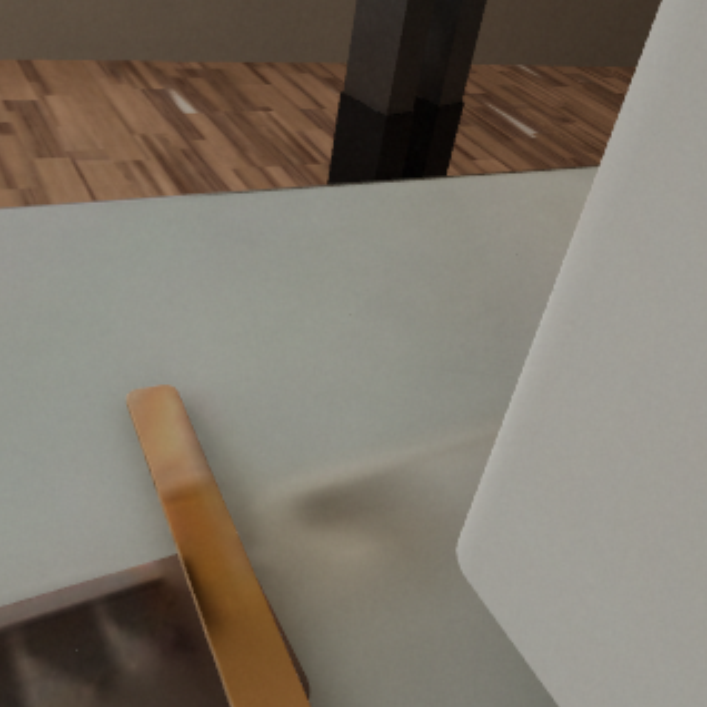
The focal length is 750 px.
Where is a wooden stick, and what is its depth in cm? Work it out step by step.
Location: (194, 512)
Edges: (198, 612), (260, 589)
Apparent size = sqrt((260 - 198)^2 + (612 - 589)^2) = 66 px
True size: about 1.2 cm
Distance from the camera = focal length * true size / apparent size = 750 * 1.2 / 66 = 13.6 cm
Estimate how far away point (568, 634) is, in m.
0.125
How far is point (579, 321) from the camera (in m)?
0.109
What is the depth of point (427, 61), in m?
0.926
